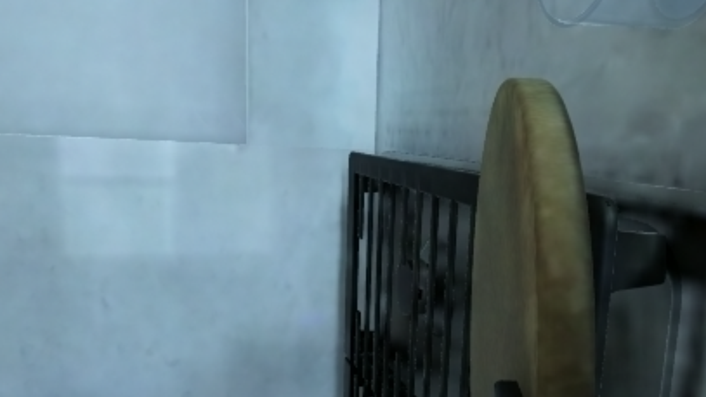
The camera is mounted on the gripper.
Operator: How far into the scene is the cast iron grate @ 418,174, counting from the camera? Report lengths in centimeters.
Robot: About 51.0 centimeters.
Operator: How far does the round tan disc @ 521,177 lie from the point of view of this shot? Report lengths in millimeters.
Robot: Close to 162 millimeters.
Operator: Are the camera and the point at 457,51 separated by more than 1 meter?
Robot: No.
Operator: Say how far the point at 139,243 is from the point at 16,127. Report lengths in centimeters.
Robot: Best guess: 16.7 centimeters.
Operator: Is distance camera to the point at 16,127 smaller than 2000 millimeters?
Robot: Yes.
